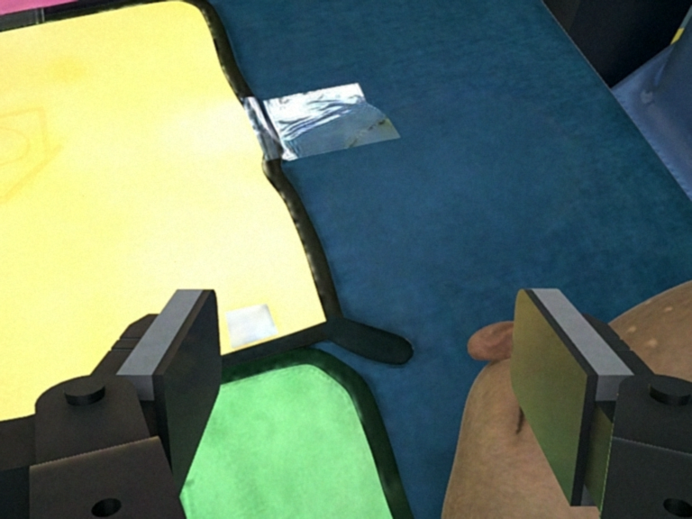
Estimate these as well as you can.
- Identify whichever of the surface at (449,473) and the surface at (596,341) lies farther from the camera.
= surface at (449,473)
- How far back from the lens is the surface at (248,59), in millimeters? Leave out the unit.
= 443
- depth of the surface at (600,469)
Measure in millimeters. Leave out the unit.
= 91
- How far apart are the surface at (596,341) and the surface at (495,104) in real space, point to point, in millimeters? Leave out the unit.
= 346
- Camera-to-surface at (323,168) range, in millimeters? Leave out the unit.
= 396
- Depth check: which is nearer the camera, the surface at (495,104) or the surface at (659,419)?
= surface at (659,419)
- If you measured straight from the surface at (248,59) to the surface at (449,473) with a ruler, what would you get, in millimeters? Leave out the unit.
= 295
